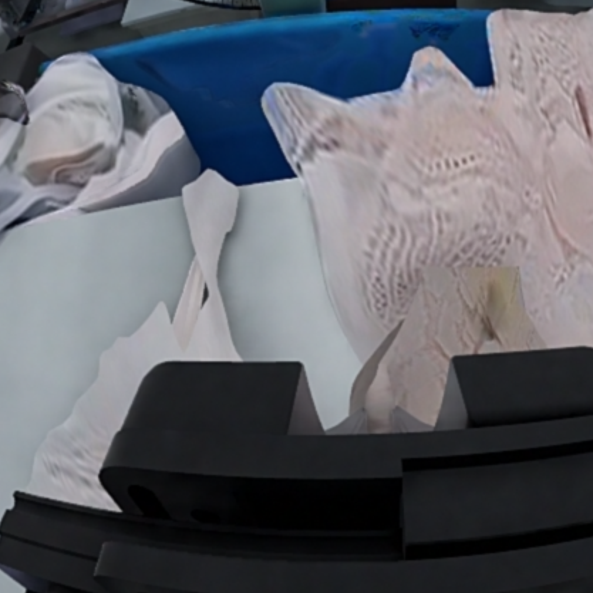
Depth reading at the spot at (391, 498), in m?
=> 0.045m
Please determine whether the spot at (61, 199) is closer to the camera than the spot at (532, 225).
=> no
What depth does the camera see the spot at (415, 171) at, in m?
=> 0.253m
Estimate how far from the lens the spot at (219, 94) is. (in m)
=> 0.465m
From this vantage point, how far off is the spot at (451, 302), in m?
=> 0.182m
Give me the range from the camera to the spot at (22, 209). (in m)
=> 0.345m
